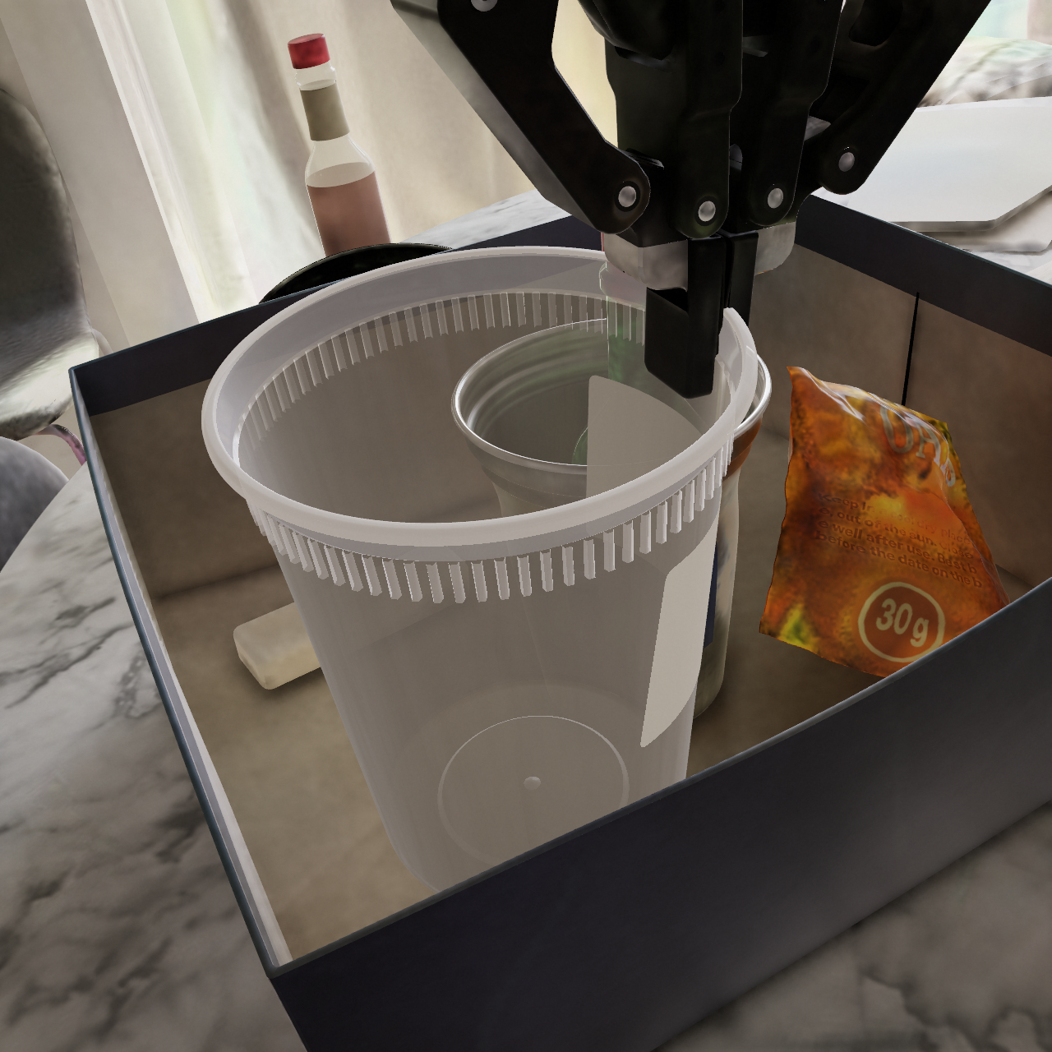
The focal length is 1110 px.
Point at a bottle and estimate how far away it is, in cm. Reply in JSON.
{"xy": [339, 185], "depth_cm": 68.2}
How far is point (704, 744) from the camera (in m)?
0.39
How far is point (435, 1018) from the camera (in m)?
0.24
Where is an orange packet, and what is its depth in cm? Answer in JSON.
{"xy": [891, 534], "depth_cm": 34.9}
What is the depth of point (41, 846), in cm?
40.3
